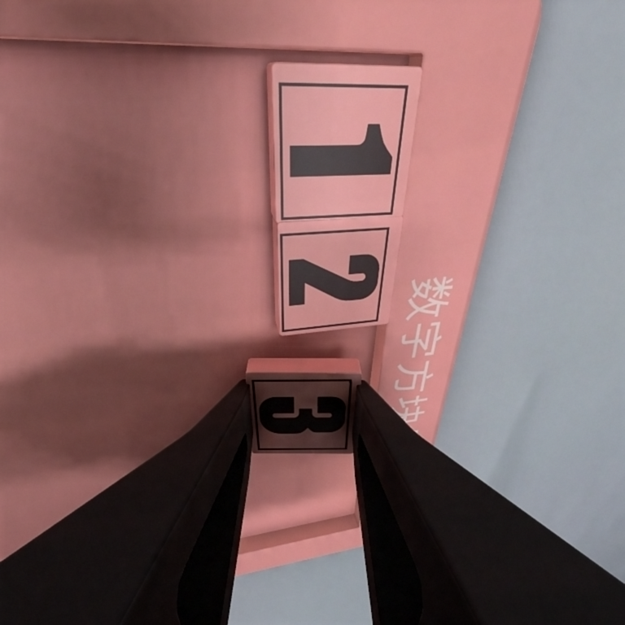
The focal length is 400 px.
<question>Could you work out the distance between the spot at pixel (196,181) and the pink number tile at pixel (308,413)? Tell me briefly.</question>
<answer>They're about 0.065 meters apart.</answer>
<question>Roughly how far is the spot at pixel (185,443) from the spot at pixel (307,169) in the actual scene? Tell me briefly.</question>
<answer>Just about 0.058 meters.</answer>
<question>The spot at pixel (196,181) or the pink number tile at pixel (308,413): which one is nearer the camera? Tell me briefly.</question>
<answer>The spot at pixel (196,181) is nearer the lens.</answer>
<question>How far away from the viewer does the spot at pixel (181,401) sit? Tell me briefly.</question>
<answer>Around 0.114 meters.</answer>
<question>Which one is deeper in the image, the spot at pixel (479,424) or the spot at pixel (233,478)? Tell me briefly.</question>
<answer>Probably the spot at pixel (479,424).</answer>
